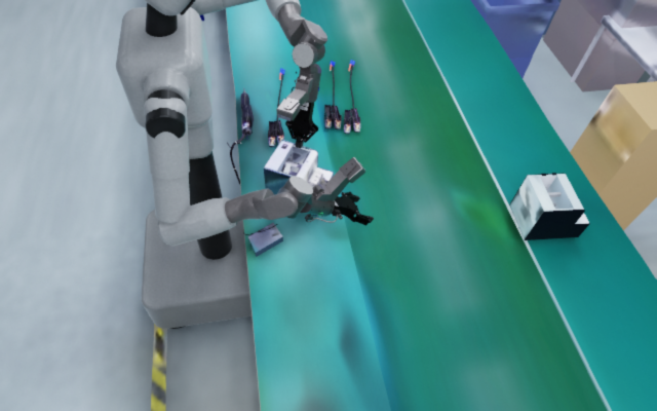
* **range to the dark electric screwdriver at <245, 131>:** 5.2ft.
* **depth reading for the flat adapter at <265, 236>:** 4.4ft.
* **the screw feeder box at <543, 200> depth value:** 4.2ft.
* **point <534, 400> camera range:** 3.7ft.
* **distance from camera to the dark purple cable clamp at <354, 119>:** 5.5ft.
